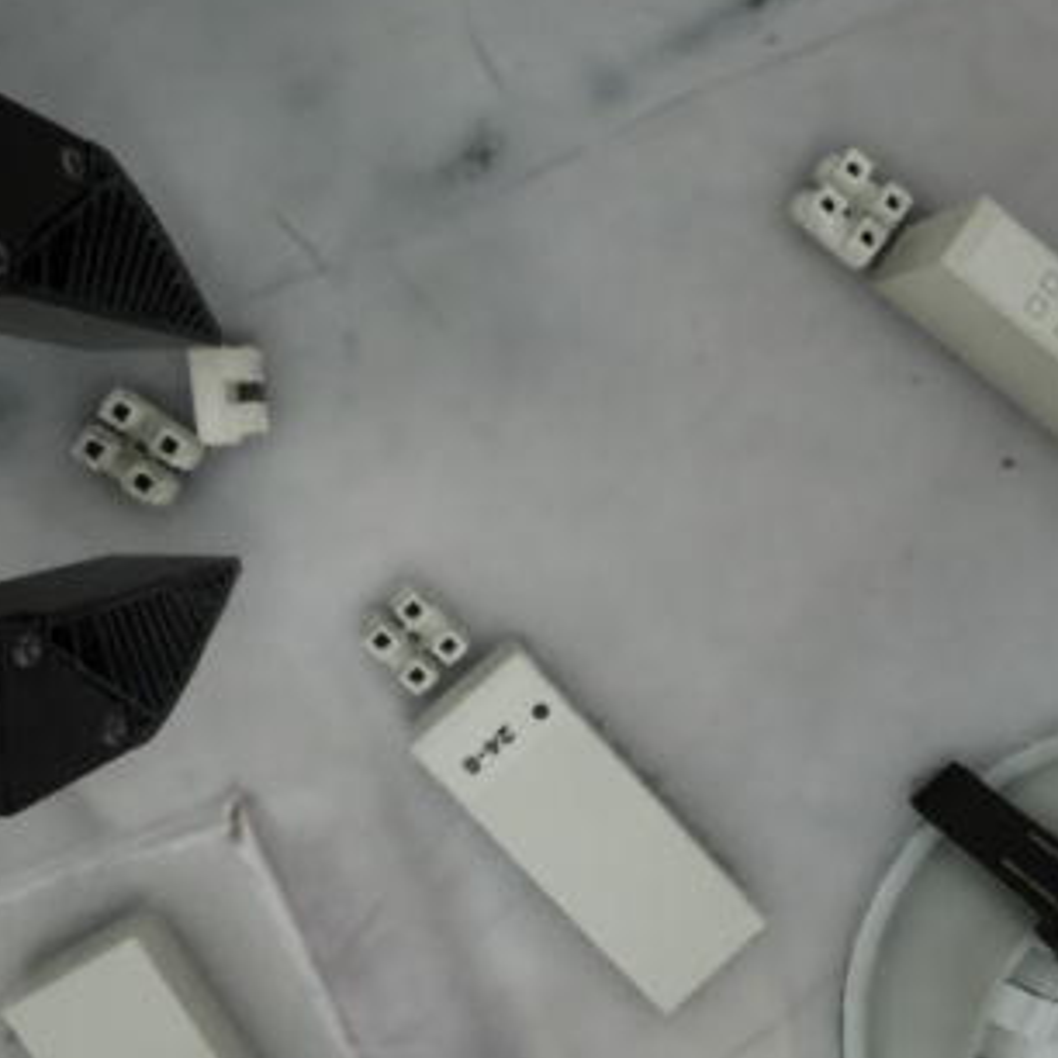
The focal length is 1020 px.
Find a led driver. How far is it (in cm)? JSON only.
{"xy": [509, 786], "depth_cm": 24.3}
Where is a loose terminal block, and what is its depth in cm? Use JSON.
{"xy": [98, 447], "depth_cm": 22.8}
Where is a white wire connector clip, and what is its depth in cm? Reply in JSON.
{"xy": [223, 375], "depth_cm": 22.4}
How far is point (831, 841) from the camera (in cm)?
27.6
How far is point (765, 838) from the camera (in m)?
0.274
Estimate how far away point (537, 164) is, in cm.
24.5
